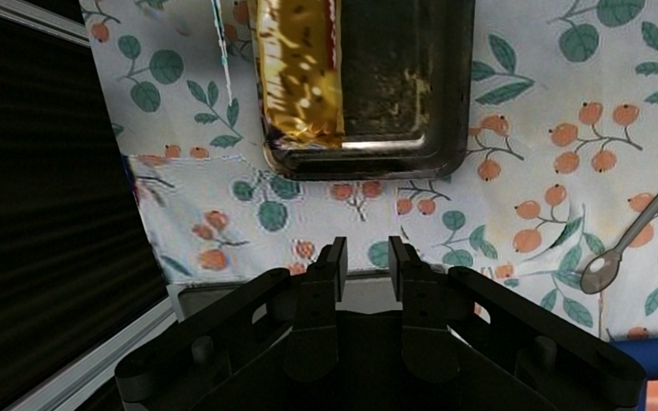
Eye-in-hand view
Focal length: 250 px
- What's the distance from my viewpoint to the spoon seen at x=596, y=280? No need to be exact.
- 22 centimetres
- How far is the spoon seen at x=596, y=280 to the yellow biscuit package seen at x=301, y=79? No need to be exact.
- 34 centimetres
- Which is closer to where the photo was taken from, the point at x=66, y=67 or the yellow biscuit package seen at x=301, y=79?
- The yellow biscuit package seen at x=301, y=79
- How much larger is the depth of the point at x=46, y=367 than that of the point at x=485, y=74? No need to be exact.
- 12 centimetres
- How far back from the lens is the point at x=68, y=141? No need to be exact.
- 44 centimetres
